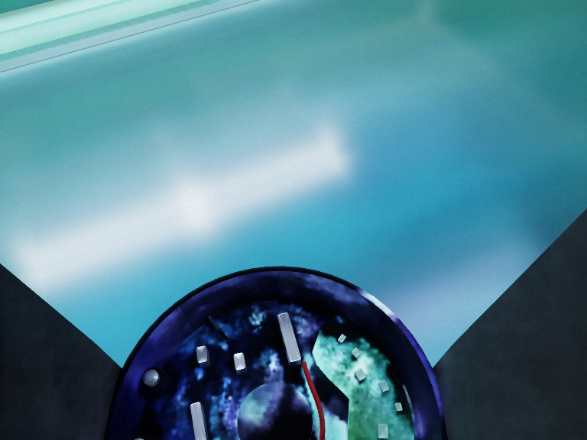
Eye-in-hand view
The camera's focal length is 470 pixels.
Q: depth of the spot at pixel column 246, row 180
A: around 22 centimetres
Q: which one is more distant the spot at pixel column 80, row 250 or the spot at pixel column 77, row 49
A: the spot at pixel column 77, row 49
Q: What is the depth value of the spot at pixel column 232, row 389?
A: around 9 centimetres
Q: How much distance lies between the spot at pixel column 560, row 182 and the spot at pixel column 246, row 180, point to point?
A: around 14 centimetres
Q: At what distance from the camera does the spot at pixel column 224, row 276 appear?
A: around 9 centimetres
